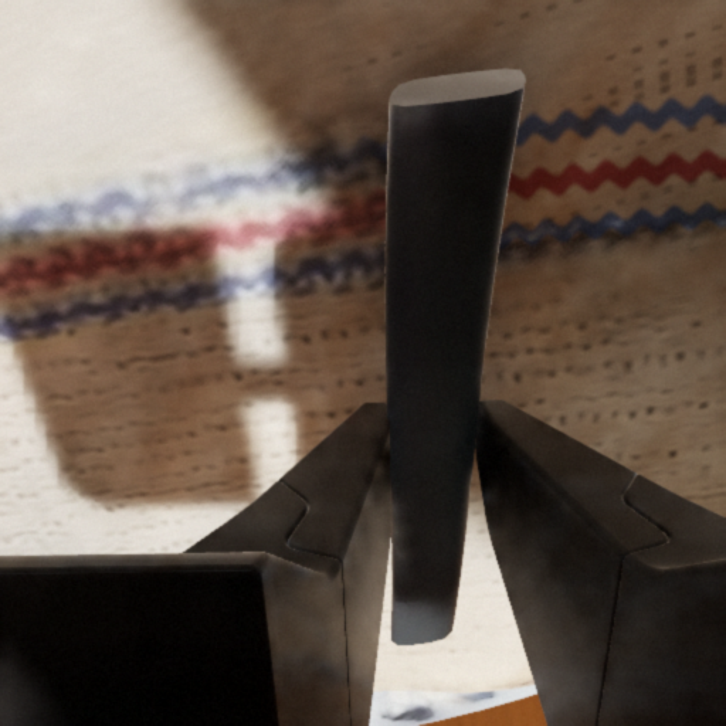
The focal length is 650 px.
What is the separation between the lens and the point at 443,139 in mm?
73

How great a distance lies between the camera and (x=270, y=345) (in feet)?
0.434

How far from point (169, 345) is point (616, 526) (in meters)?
0.098

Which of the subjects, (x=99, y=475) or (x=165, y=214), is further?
(x=99, y=475)

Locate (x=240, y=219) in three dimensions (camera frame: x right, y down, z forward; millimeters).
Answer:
(-23, -27, 119)

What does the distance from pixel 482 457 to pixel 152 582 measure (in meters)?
0.074

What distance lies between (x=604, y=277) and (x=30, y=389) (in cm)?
12.1

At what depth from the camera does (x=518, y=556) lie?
0.084 m

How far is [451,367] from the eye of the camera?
90 mm

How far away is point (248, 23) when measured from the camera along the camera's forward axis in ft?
0.339

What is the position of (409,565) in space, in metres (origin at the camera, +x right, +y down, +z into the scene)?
(0.008, 0.035, 0.113)

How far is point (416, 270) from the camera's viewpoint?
3.22 inches

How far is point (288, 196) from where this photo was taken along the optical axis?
117 mm

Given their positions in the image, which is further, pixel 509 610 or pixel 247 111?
pixel 509 610

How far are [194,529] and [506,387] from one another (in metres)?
0.083

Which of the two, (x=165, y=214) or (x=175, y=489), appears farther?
(x=175, y=489)

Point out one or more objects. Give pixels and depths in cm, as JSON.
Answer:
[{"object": "black bar", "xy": [470, 153], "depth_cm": 7.4}]

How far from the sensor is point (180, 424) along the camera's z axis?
0.143 m
